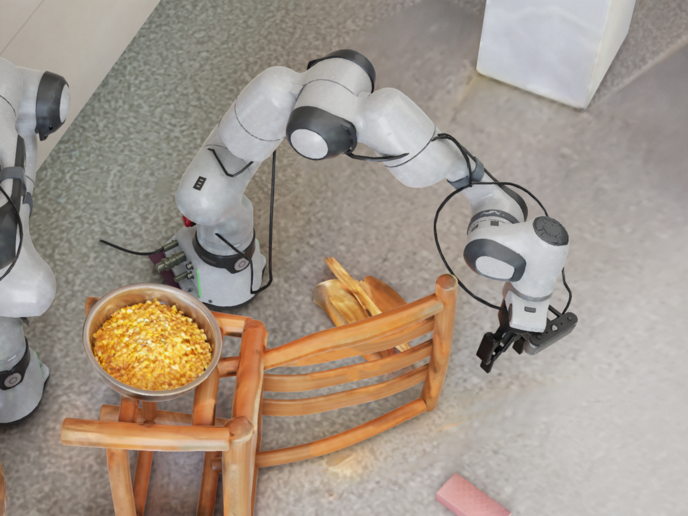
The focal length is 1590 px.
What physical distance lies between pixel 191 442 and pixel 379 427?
532 millimetres

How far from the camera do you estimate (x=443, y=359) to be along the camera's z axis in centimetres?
293.4

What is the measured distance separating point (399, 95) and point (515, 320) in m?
0.470

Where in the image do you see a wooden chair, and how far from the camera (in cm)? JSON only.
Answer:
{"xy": [250, 406], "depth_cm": 261.8}

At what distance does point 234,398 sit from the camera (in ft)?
8.658

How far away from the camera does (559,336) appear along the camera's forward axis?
9.474 ft

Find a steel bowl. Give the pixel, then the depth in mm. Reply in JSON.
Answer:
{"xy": [212, 330], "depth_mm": 2678}

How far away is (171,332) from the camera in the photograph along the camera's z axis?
265.1cm

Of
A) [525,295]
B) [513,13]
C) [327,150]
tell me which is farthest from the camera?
[513,13]

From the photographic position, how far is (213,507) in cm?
288.8

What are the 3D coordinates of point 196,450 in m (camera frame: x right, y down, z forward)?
(-0.240, 0.313, 2.592)

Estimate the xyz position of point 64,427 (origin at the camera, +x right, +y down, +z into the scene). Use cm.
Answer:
(-45.5, 27.5, 259.0)

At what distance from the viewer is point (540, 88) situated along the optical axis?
3.607 m

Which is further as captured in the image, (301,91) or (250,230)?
(250,230)

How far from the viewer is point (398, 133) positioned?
104.70 inches

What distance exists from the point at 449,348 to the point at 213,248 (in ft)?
1.658

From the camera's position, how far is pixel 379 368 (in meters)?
2.902

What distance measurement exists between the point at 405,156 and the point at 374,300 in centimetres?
60.8

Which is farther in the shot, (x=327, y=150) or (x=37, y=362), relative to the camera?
(x=37, y=362)
